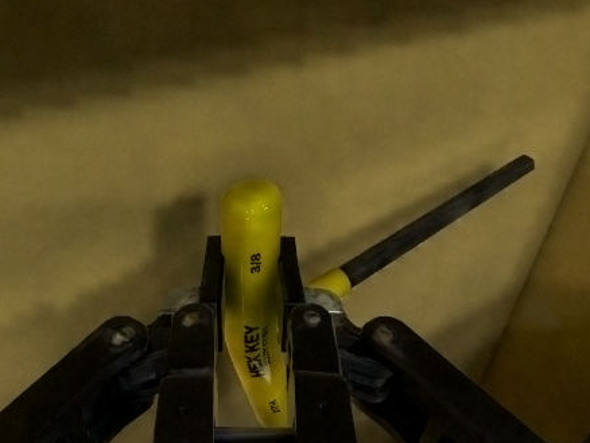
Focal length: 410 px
Nearer to camera: the point at x=69, y=233, or the point at x=49, y=438?
Answer: the point at x=49, y=438
How far is the point at x=209, y=84 from me, looking through this camera? Roughly is fine.
Answer: 5 inches
Depth estimate for the point at x=361, y=218, please. Roughly is fine.
Answer: 9 inches
I want to know how far the point at x=49, y=438 is from the point at x=352, y=49. Roughly is fine.
Answer: 6 inches
hey which is further back, the point at x=352, y=49 or the point at x=404, y=358
Answer: the point at x=352, y=49
What is the distance between the camera and the point at x=379, y=30? Roughly is fine.
Answer: 7 inches
Estimate how far the point at x=404, y=358 lies from the point at x=361, y=218 in the physical scene. Roughly is fine.
Answer: 5 inches
